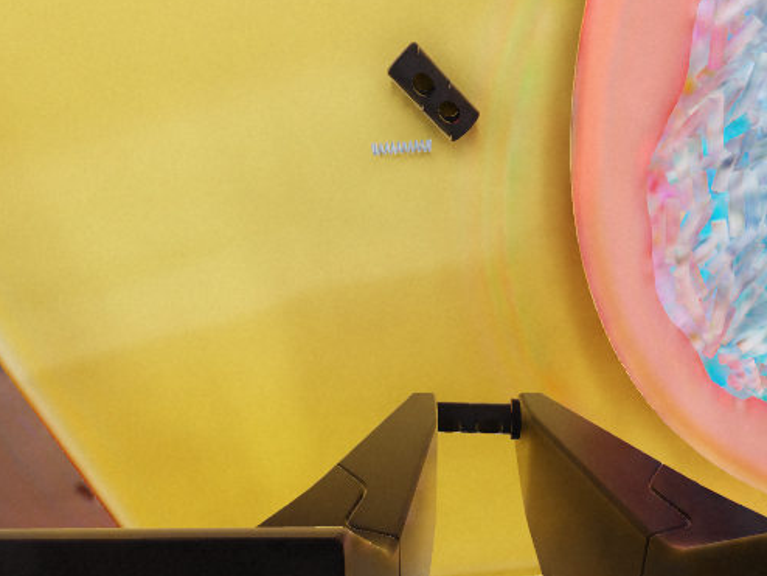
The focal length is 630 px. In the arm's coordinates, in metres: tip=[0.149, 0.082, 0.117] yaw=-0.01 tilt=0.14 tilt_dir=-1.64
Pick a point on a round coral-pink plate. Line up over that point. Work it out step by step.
Round coral-pink plate: at (628, 128)
Where the gripper would land: (457, 307)
Gap right in the picture ≈ 0.028 m
Gap up in the picture ≈ 0.046 m
Picture right, in the arm's axes = (cos(yaw), sin(yaw)) = (cos(-0.01), sin(-0.01)) = (1.000, -0.010)
Picture up, in the arm's axes = (-sin(yaw), cos(yaw)) = (0.010, 1.000)
Move = gap right × picture right + gap up × picture up = 0.028 × (1.000, -0.010) + 0.046 × (0.010, 1.000) = (0.028, 0.046) m
Goal = tip + move = (0.149, 0.082) + (0.028, 0.046) = (0.177, 0.128) m
Distance to move = √(0.028² + 0.046²) = 0.054 m
Lined up before the move (within 0.02 m)? 0.054 ≥ 0.02, so no
